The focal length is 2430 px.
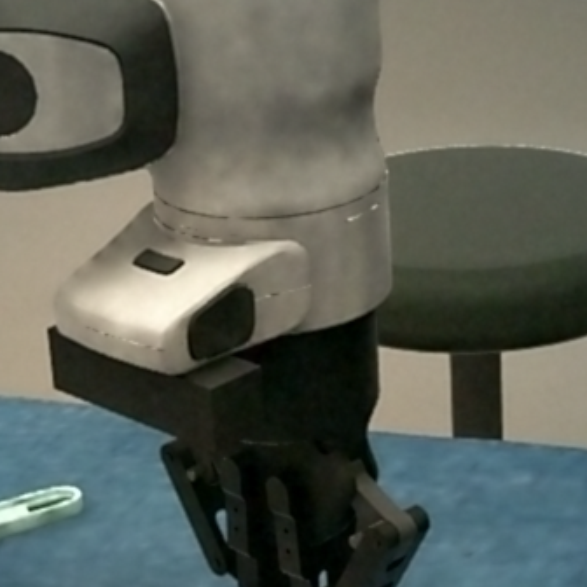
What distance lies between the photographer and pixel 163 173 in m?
0.887

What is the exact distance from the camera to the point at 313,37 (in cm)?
85.3

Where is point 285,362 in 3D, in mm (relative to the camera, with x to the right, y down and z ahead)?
(-3, 26, 902)

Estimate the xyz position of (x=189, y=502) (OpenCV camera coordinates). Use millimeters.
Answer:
(-43, 86, 994)

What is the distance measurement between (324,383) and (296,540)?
7.2cm

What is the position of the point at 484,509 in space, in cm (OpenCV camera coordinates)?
(9.3, 10.5, 118.3)

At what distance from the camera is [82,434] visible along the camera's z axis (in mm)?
1290

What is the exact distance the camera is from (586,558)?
1131 mm

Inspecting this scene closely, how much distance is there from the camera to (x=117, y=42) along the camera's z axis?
0.845 meters

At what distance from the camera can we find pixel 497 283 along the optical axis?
6.145 feet

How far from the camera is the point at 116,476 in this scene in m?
1.241

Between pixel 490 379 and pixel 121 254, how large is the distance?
119.0 cm

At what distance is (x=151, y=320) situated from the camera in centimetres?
85.5

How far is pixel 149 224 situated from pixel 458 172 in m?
1.206

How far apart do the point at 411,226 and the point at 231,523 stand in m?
1.028

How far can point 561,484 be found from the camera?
1202 millimetres

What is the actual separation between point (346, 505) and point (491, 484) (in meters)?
0.287
